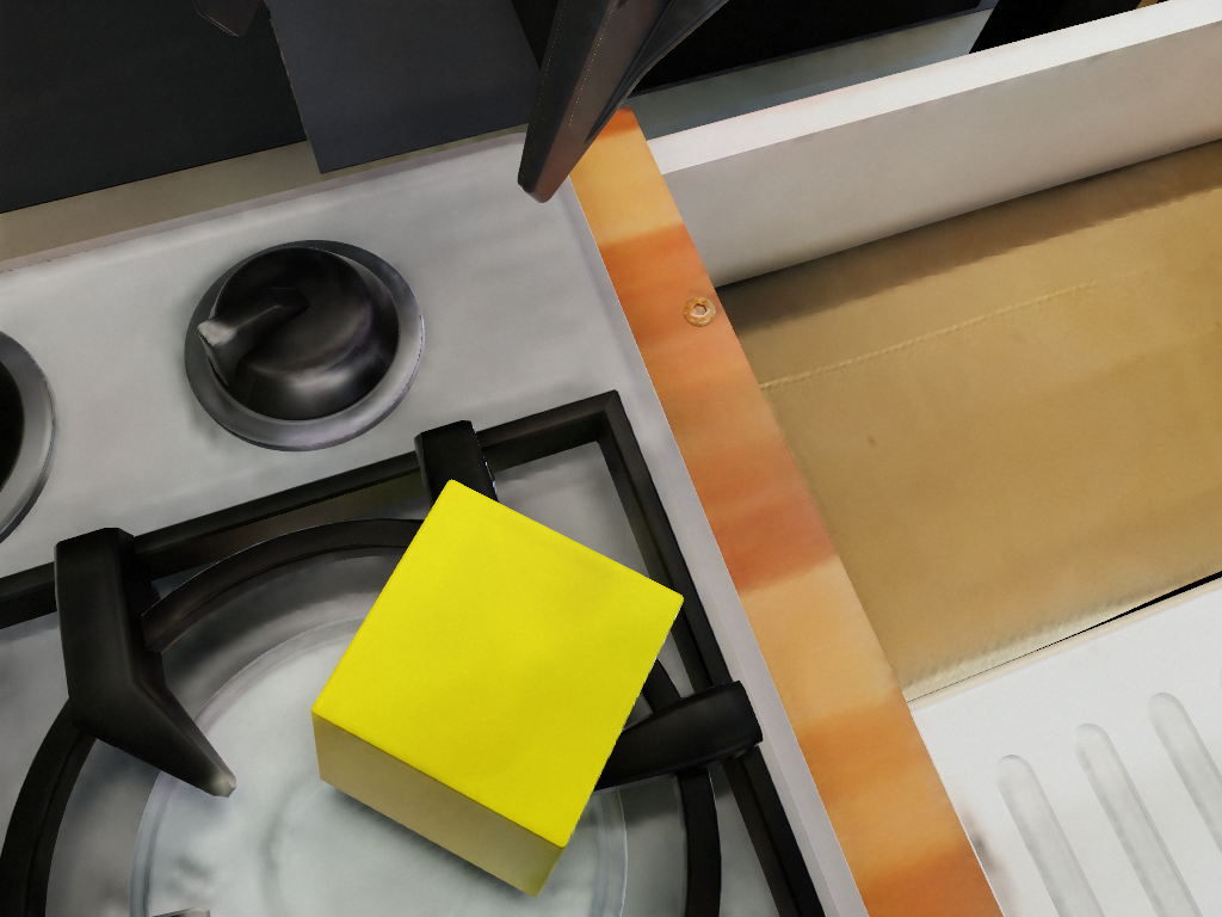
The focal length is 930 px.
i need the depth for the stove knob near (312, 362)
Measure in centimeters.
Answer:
18.1
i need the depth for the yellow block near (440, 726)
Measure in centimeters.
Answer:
13.0
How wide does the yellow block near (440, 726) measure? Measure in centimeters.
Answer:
4.0
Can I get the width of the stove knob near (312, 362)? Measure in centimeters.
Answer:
3.6
